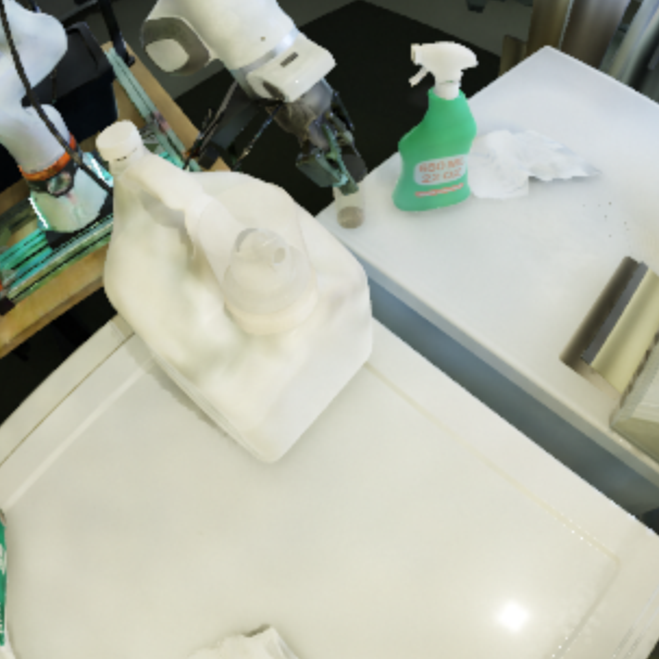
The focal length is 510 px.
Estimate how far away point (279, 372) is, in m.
0.330
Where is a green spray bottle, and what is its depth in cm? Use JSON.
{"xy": [444, 127], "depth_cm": 62.3}
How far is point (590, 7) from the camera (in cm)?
111.1
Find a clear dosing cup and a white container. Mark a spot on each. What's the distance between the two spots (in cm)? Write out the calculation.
Clear dosing cup: at (246, 259), depth ≈ 26.5 cm
White container: at (190, 325), depth ≈ 32.2 cm
Offset across the image ≈ 7.1 cm
Depth offset = 32.2 - 26.5 = 5.7 cm
Straight-line distance = sqrt(offset across the image^2 + depth offset^2) = sqrt(7.1^2 + 5.7^2) = 9.1 cm
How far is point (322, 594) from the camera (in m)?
0.405
